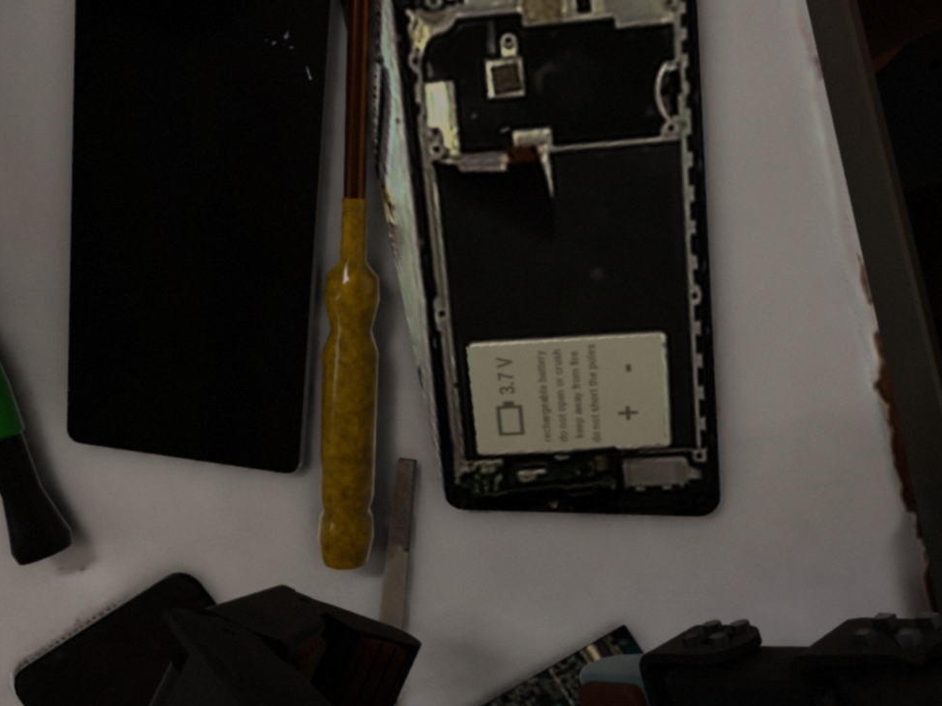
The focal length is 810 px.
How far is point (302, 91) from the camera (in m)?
0.216
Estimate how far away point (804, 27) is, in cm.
20.5
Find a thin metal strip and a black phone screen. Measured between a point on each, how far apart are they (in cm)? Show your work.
Thin metal strip: at (401, 557), depth ~ 24.1 cm
Black phone screen: at (238, 45), depth ~ 21.6 cm
Difference across the image ~ 14.8 cm
Depth difference = 24.1 - 21.6 = 2.5 cm
Total distance = sqrt(difference across the image**2 + depth difference**2) = sqrt(14.8**2 + 2.5**2) = 15.0 cm
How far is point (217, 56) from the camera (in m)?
0.217
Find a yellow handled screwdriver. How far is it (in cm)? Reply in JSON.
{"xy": [359, 360], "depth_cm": 21.8}
